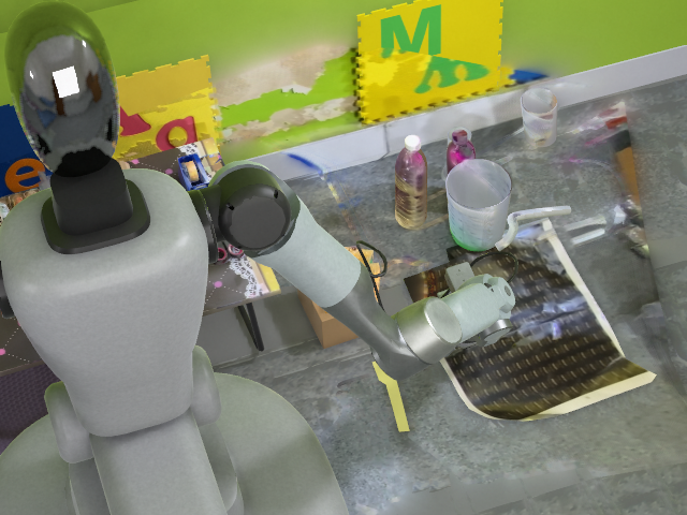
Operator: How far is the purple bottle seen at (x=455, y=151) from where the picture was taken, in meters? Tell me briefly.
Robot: 3.38 m, roughly.
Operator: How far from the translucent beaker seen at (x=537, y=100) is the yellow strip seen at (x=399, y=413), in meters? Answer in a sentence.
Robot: It's about 0.78 m.
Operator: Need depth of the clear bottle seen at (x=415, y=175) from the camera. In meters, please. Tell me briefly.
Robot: 3.34 m or so.
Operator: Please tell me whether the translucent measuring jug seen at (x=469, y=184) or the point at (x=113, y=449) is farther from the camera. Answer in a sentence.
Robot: That would be the translucent measuring jug seen at (x=469, y=184).
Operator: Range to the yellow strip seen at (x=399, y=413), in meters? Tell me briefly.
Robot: Close to 3.17 m.
